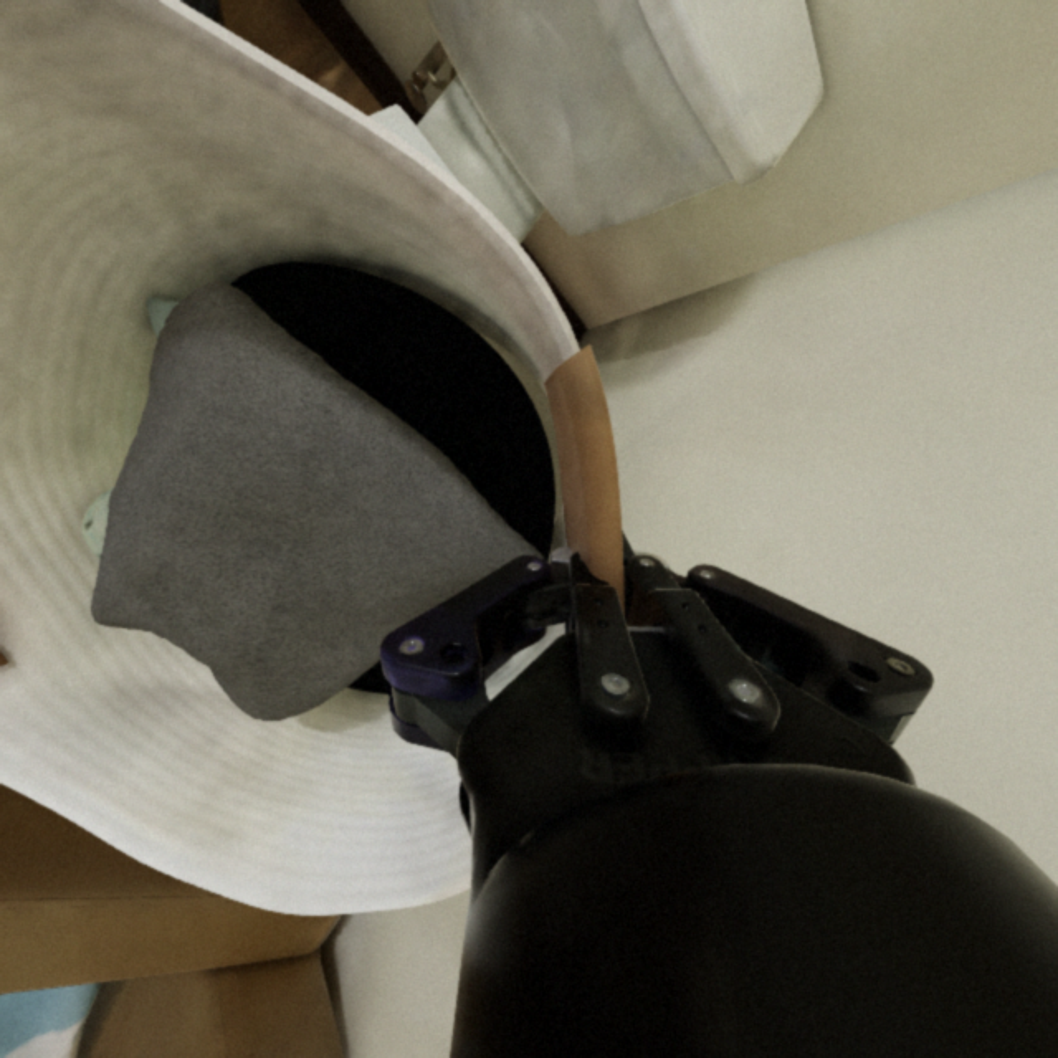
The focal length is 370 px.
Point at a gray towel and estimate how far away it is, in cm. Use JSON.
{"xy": [235, 450], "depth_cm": 18.3}
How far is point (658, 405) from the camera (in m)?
0.73
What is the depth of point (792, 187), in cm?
58.7
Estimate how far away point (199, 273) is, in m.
0.24
